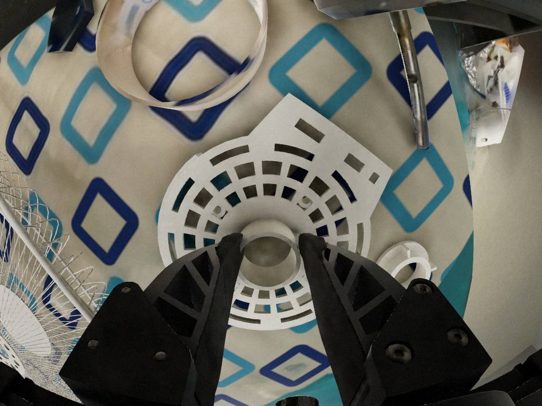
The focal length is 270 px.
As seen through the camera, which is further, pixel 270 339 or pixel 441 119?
pixel 270 339

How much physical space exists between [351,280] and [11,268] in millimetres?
285

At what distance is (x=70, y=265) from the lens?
0.159 m

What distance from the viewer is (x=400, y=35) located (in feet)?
0.322

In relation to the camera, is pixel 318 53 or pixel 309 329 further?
pixel 309 329

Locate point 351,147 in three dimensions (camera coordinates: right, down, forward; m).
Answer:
(0.038, -0.026, 0.118)

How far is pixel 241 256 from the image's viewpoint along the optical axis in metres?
0.114

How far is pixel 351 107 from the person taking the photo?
0.447ft

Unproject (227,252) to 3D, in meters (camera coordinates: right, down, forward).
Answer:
(-0.015, 0.017, 0.092)

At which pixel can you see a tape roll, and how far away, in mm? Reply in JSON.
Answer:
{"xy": [120, 22], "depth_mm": 100}

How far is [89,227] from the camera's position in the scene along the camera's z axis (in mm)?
151

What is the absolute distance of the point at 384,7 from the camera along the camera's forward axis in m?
0.072

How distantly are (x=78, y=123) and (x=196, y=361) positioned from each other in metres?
0.159

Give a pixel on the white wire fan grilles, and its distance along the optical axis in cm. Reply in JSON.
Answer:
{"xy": [10, 310], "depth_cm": 17.0}

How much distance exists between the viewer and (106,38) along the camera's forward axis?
0.307 ft

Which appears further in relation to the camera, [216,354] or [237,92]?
[237,92]

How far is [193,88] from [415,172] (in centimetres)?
14.0

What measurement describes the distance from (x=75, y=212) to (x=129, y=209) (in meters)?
0.045

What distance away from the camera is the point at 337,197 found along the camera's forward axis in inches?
4.90

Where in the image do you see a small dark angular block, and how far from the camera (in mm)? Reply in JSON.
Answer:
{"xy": [64, 30], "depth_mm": 102}
